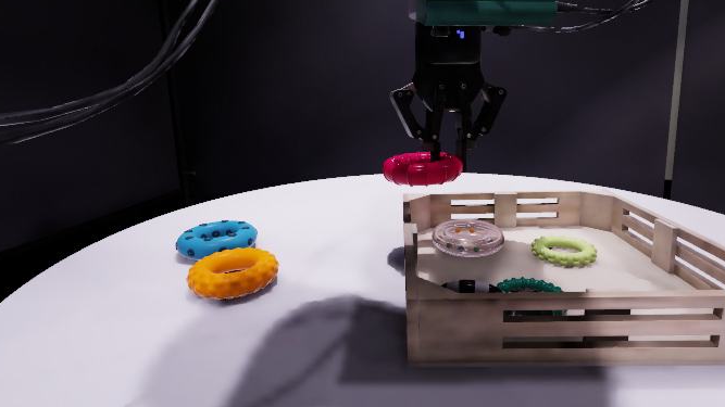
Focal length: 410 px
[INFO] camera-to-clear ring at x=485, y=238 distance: 0.463 m
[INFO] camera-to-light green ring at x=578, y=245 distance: 0.461 m
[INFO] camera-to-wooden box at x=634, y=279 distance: 0.397 m
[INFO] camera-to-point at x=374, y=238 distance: 0.557 m
